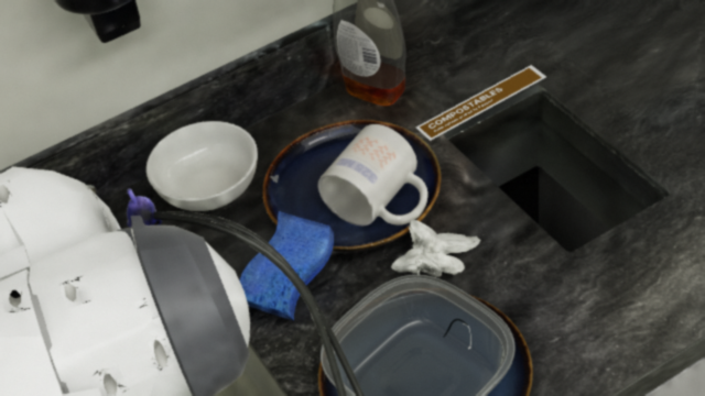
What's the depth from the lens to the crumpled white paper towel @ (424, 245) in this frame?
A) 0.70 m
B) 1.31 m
B) 1.31 m
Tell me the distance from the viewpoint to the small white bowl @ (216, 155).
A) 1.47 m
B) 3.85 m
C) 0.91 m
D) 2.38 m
A) 1.47 m
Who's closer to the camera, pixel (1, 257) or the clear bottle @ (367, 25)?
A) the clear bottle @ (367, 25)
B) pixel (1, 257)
B) pixel (1, 257)
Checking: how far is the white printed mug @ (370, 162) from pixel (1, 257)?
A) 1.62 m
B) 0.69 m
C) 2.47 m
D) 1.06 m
B) 0.69 m
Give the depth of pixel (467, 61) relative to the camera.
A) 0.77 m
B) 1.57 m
B) 1.57 m
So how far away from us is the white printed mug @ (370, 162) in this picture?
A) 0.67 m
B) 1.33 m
B) 1.33 m
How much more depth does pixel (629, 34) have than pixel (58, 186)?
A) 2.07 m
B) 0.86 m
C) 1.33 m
B) 0.86 m
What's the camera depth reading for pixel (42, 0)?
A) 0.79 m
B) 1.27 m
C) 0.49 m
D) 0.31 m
B) 1.27 m
